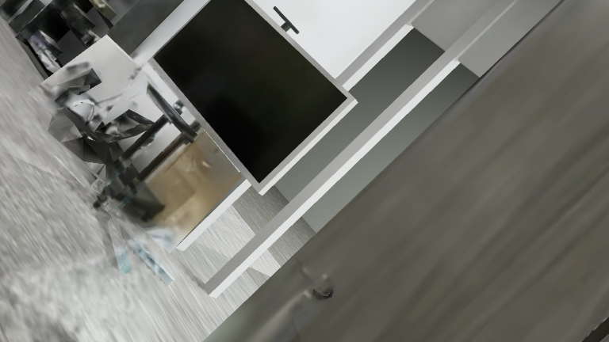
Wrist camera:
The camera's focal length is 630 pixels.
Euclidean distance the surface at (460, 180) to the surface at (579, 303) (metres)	0.33
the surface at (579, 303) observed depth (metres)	1.13
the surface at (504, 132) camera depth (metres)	1.30
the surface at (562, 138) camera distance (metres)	1.25
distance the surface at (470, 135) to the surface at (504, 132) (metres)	0.07
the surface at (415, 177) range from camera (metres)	1.34
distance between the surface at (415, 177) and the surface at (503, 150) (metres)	0.19
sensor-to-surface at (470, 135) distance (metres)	1.33
